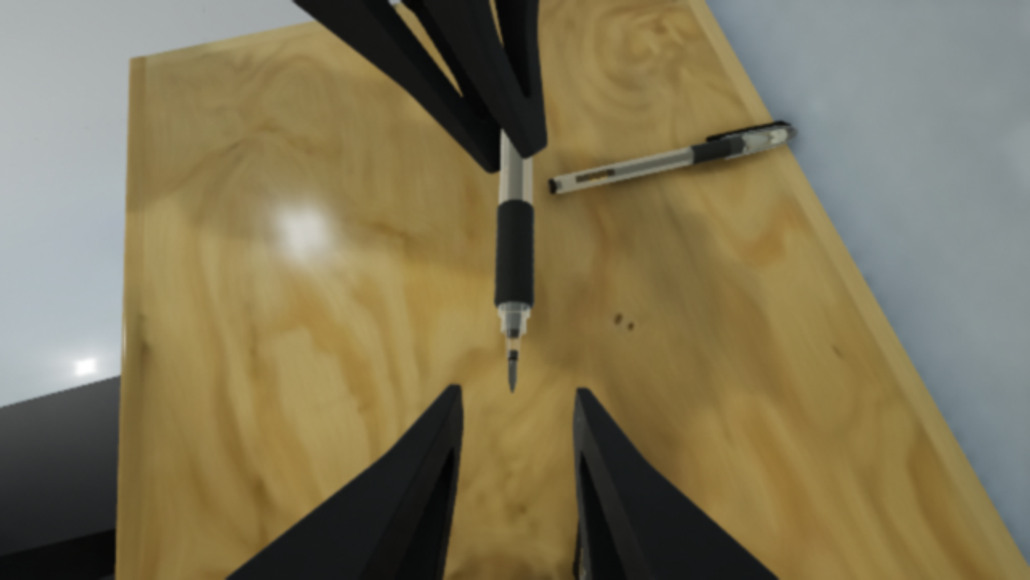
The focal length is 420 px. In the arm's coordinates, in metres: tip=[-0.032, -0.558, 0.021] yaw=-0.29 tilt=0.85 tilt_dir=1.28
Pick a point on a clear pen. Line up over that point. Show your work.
Clear pen: pixel (573, 179)
Going straight down, the gripper lands at: (521, 416)
Gap right in the picture ~ 0.027 m
Gap up in the picture ~ 0.129 m
Picture right, in the arm's axes = (cos(yaw), sin(yaw)) = (cos(-0.29), sin(-0.29)) = (0.958, -0.286)
Picture up, in the arm's axes = (-sin(yaw), cos(yaw)) = (0.286, 0.958)
Move = gap right * picture right + gap up * picture up = 0.027 * (0.958, -0.286) + 0.129 * (0.286, 0.958) = (0.063, 0.116) m
New position = tip + move = (-0.032, -0.558) + (0.063, 0.116) = (0.031, -0.442) m
Length of the move = sqrt(0.063**2 + 0.116**2) = 0.132 m
Already lined up (within 0.02 m)? 0.132 >= 0.02, so no
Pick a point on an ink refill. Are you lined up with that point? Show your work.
Ink refill: pixel (515, 334)
Going straight down, the gripper lands at: (521, 416)
Gap right in the picture ~ -0.001 m
Gap up in the picture ~ 0.017 m
Picture right, in the arm's axes = (cos(yaw), sin(yaw)) = (cos(-0.29), sin(-0.29)) = (0.958, -0.286)
Picture up, in the arm's axes = (-sin(yaw), cos(yaw)) = (0.286, 0.958)
Move = gap right * picture right + gap up * picture up = -0.001 * (0.958, -0.286) + 0.017 * (0.286, 0.958) = (0.004, 0.017) m
New position = tip + move = (-0.032, -0.558) + (0.004, 0.017) = (-0.028, -0.541) m
Length of the move = sqrt(0.004**2 + 0.017**2) = 0.017 m
Lined up (within 0.02 m)? 0.017 < 0.02, so yes
